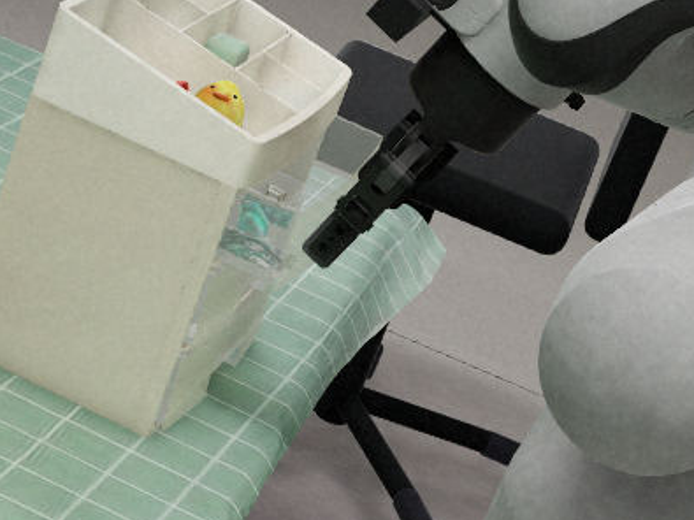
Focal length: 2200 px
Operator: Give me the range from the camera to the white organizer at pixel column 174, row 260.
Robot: about 4.6 feet
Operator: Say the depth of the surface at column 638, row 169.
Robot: about 9.1 feet
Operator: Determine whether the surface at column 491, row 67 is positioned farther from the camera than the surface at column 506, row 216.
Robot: no
